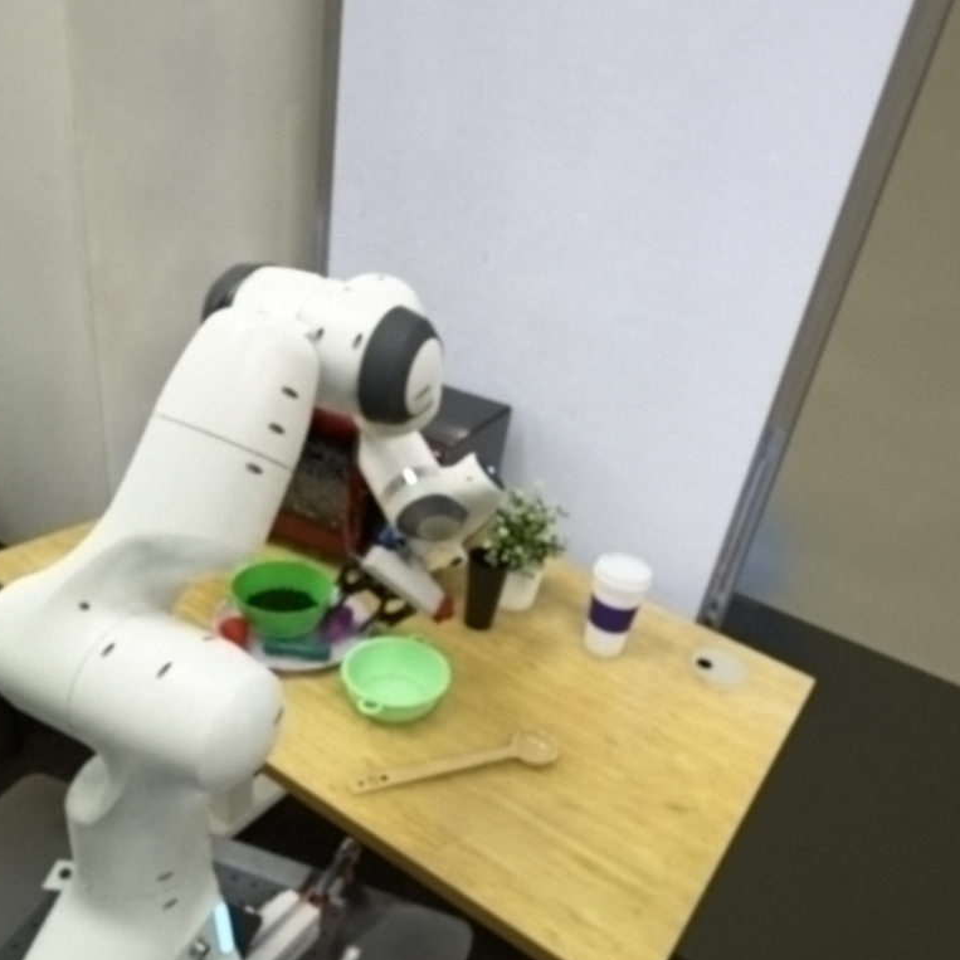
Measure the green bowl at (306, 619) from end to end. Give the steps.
Real size ≈ 15.6 cm
Opposite edges: (232, 598), (330, 598)
Size in the image = 330 - 232 = 98 px
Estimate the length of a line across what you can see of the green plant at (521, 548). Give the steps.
Real size ≈ 12.5 cm
Opposite edges: (486, 525), (544, 563)
Size in the image = √((544 - 486)² + (563 - 525)²) = 69 px
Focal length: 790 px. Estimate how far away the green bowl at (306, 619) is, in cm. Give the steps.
Distance = focal length · real size / size in the image = 790 · 15.6 / 98 = 125.8 cm
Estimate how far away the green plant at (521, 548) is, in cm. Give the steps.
Distance = focal length · real size / size in the image = 790 · 12.5 / 69 = 143.1 cm
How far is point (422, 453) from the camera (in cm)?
106.7
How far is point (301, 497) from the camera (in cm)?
141.0
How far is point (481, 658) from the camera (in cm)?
130.0
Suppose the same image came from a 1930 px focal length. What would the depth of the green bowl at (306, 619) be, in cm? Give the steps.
Distance = focal length · real size / size in the image = 1930 · 15.6 / 98 = 307.2 cm
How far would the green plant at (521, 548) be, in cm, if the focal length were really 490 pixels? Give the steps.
Distance = focal length · real size / size in the image = 490 · 12.5 / 69 = 88.8 cm
